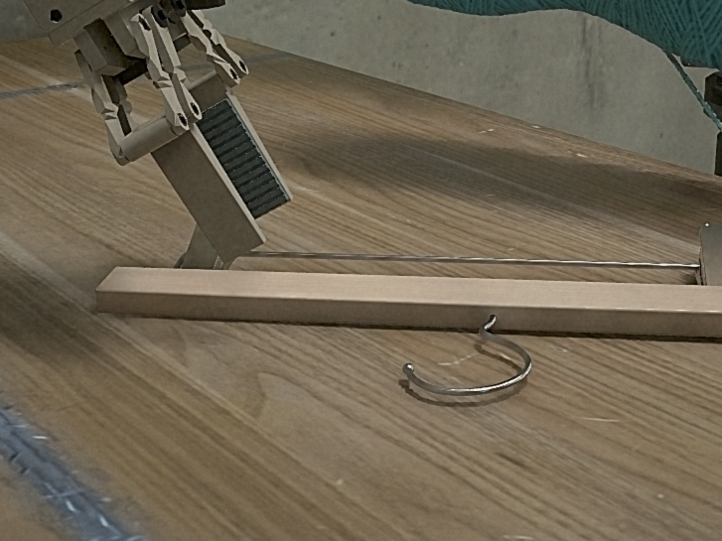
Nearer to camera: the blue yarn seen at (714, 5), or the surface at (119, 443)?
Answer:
The surface at (119, 443)
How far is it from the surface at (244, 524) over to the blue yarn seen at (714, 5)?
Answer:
~37.0 cm
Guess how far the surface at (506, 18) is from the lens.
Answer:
~157.4 cm
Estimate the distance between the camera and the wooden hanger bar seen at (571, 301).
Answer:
~56.1 cm
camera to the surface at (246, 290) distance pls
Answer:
~58.0 cm
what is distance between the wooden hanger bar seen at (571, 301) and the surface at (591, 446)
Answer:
~10.4 cm
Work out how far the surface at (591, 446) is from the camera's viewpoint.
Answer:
~47.0 cm
